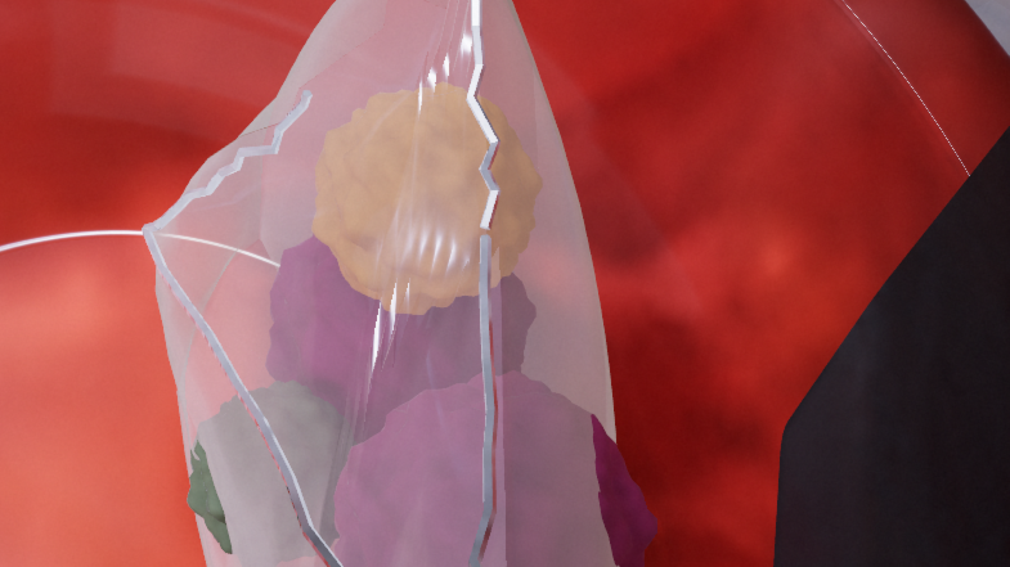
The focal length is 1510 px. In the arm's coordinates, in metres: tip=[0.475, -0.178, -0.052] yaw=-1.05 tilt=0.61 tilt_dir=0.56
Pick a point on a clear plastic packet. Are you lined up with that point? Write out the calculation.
Clear plastic packet: pixel (394, 241)
Spot straight below the gripper: (328, 530)
Offset right in the image: about 0.005 m
Offset up in the image: about 0.018 m
Image right, in the arm's axes = (cos(yaw), sin(yaw)) = (cos(-1.05), sin(-1.05)) = (0.498, -0.867)
Image up, in the arm's axes = (-sin(yaw), cos(yaw)) = (0.867, 0.498)
Move = offset right * image right + offset up * image up = 0.005 * (0.498, -0.867) + 0.018 * (0.867, 0.498) = (0.018, 0.005) m
New position = tip + move = (0.475, -0.178) + (0.018, 0.005) = (0.493, -0.173) m
Length of the move = sqrt(0.018^2 + 0.005^2) = 0.019 m
Lined up (within 0.02 m)? 0.019 < 0.02, so yes
